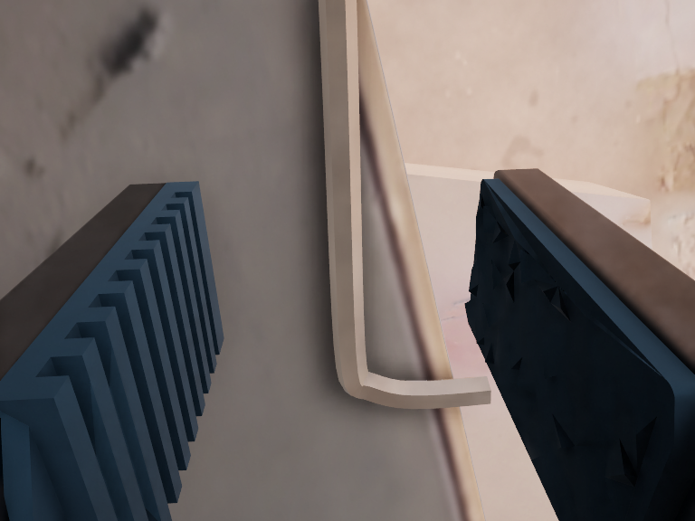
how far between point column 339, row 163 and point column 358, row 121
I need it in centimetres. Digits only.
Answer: 0.9
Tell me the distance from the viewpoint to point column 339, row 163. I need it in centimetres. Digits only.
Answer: 10.3
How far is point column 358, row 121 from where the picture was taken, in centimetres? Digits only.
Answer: 10.3
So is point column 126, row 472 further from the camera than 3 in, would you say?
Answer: No
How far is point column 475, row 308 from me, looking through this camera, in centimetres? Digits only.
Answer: 7.1
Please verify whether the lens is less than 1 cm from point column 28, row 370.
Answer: No
